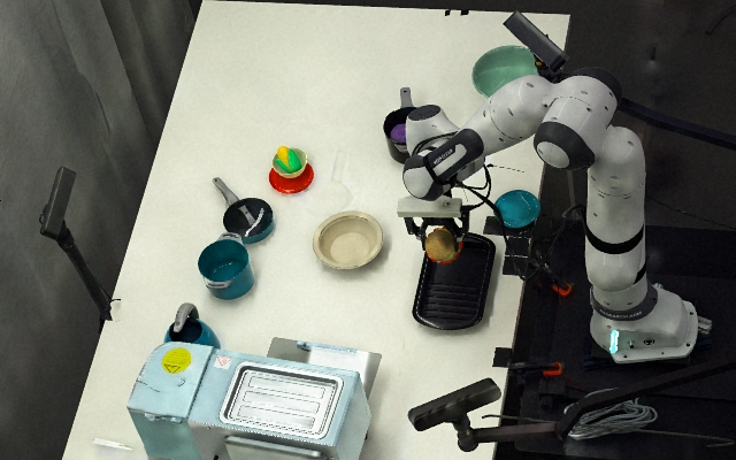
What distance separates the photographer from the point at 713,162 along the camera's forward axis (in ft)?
18.51

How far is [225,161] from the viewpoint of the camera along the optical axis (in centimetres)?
487.7

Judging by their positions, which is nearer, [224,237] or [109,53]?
[224,237]

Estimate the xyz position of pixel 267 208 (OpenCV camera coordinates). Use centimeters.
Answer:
(-22.6, -4.8, 473.0)

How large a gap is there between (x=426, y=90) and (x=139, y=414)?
3.716 feet

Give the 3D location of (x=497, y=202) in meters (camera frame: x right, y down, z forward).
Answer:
(0.288, -0.060, 4.680)

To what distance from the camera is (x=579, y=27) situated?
19.682ft

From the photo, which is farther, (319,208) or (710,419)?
(319,208)

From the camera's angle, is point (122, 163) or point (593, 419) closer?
point (593, 419)

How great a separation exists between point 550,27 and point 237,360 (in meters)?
1.24

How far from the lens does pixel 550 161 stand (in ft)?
12.82

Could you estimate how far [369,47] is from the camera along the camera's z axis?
16.487ft

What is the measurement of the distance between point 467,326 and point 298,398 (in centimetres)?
45.1

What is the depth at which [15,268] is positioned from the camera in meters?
4.62

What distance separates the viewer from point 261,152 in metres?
4.88

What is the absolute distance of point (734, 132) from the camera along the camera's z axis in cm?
569.2

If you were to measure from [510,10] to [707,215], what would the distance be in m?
0.94
